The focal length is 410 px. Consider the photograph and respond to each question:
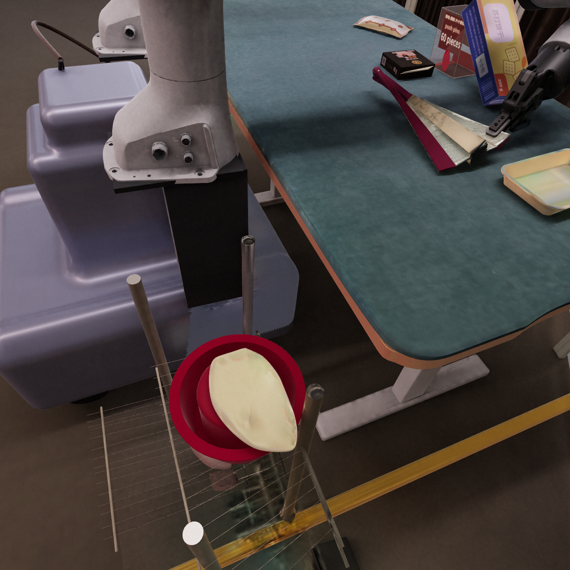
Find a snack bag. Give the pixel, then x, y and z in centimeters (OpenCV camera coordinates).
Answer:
(397,30), at (31.2, -70.3, 113.1)

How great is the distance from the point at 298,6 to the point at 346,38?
27.7cm

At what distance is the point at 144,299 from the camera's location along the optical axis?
715mm

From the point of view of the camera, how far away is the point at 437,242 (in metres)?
0.592

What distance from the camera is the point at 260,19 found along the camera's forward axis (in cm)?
116.4

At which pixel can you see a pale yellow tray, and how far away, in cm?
[550, 197], 67.9 cm

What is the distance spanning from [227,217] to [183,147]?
0.159 meters

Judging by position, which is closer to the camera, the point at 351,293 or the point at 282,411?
the point at 351,293

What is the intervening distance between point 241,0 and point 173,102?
92.0cm

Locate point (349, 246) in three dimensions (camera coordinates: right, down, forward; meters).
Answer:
(0.091, -0.055, 0.577)

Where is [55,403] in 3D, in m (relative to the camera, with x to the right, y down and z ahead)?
(-0.562, 0.291, 1.005)

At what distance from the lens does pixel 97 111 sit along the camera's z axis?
0.744 meters

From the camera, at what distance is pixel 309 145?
743mm

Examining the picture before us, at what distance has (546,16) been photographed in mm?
1209

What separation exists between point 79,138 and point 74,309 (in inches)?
14.00

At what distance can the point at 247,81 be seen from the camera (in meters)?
0.900

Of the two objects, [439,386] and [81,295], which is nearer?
[81,295]

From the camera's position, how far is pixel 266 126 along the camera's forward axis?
0.780 m

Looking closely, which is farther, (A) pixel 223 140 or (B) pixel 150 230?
(B) pixel 150 230

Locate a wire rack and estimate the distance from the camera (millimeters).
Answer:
(135, 282), 678 millimeters

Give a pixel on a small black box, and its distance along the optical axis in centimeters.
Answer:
(404, 67), 92.9 centimeters

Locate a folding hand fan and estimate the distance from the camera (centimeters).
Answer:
(451, 140), 72.5 centimeters
